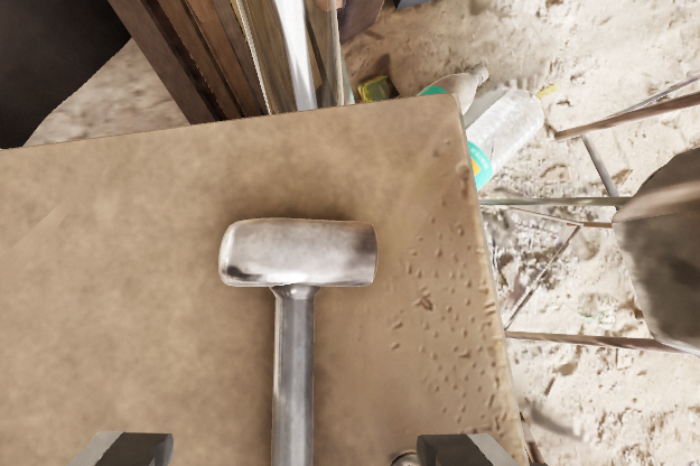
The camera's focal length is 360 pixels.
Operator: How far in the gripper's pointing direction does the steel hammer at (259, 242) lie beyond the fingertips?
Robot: Around 0.094 m.
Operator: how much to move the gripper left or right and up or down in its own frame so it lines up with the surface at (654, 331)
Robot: 0.245 m right and 0.018 m down.
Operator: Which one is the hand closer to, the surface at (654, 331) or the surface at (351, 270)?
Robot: The surface at (351, 270).
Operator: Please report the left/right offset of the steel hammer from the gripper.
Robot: 0.017 m left.
